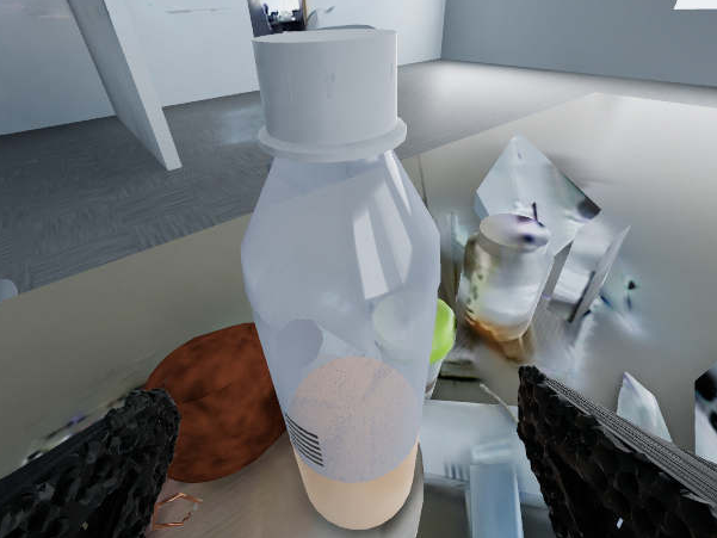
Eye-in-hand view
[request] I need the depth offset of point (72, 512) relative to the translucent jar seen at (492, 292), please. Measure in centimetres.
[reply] -36.6 cm.
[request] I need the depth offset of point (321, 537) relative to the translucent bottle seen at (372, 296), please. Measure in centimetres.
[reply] 10.1 cm.
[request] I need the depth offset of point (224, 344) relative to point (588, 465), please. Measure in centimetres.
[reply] 11.9 cm.
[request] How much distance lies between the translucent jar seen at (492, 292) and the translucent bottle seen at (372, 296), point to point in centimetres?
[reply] 37.7 cm.
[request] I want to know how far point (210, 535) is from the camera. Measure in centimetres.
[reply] 19.0 cm.
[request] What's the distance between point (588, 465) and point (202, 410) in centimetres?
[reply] 15.6 cm.
